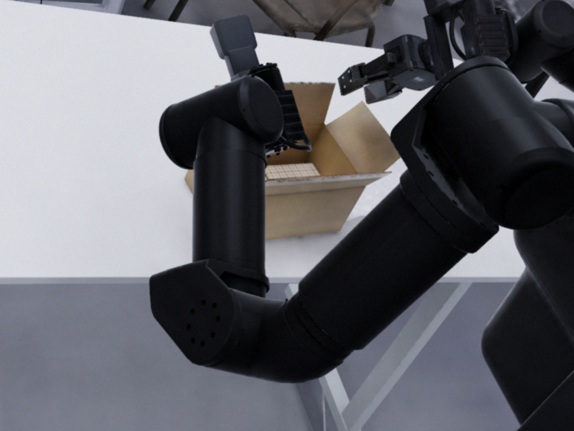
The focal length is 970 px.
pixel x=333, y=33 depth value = 268.1 cm
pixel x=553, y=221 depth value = 79.1 cm
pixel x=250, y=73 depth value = 113.2 cm
